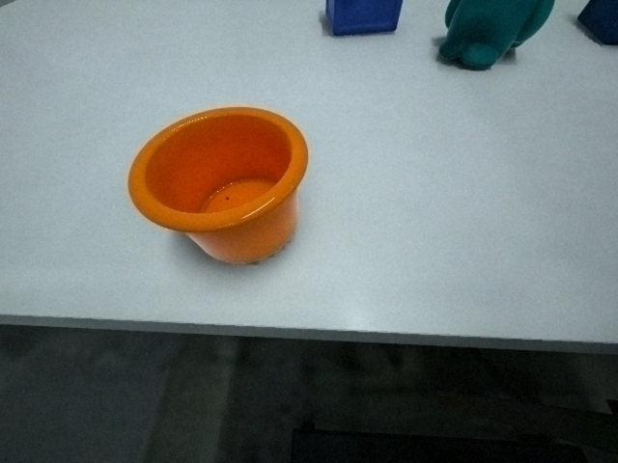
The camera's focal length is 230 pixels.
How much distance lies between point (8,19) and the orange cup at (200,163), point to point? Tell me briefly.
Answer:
Looks like 15.4 inches.
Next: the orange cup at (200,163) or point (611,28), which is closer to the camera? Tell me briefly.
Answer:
I'd say the orange cup at (200,163).
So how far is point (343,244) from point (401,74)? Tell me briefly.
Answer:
It comes to 5.6 inches.
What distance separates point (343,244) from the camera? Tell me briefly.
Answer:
Depth: 3.4 inches.
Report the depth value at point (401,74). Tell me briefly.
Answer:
The camera is 6.1 inches from point (401,74).
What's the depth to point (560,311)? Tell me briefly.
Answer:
Estimated at 2.8 inches.
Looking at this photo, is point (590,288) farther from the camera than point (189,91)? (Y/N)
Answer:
N
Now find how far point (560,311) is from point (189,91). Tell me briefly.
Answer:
Around 8.5 inches, point to point.
